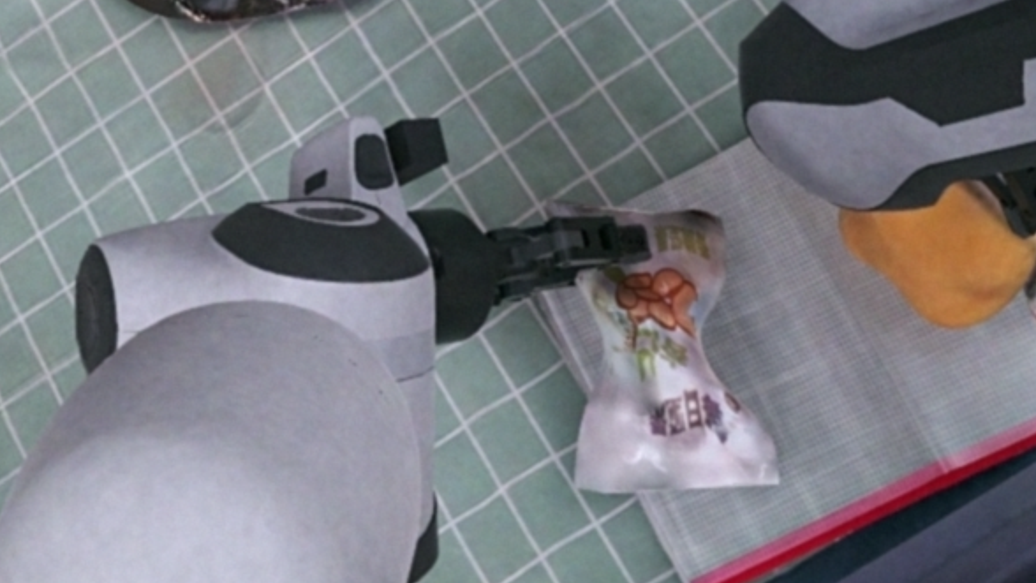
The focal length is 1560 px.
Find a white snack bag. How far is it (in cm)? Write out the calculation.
Location: (656, 384)
Edge pixels: (647, 211), (678, 489)
Size in the image = √((678 - 647)² + (489 - 211)²) = 280 px
True size ≈ 16.5 cm
Distance from the camera = focal length · true size / size in the image = 1560 · 16.5 / 280 = 91.9 cm
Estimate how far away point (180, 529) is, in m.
0.346
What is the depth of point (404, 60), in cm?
108.3
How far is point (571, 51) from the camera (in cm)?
105.6
